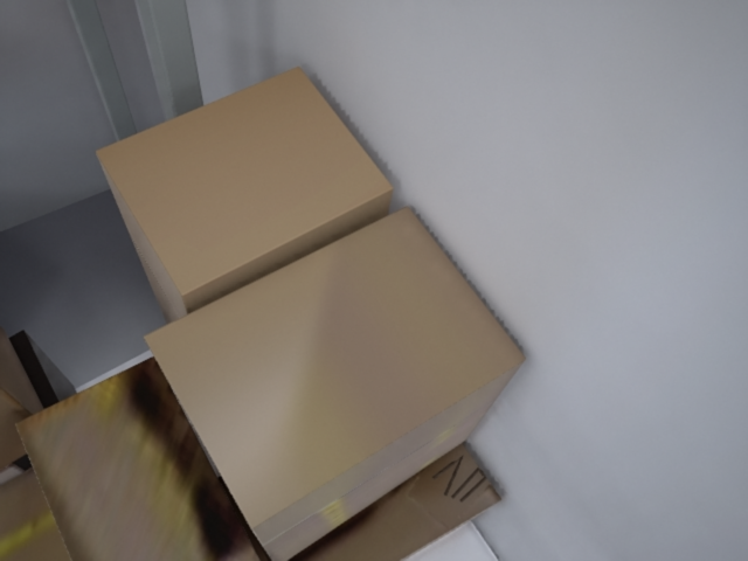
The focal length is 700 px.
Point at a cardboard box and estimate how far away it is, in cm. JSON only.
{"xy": [343, 366], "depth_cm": 65.0}
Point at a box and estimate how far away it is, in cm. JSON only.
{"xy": [46, 373], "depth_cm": 89.7}
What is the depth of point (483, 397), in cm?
71.2
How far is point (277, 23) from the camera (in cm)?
82.1
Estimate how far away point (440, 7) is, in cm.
53.5
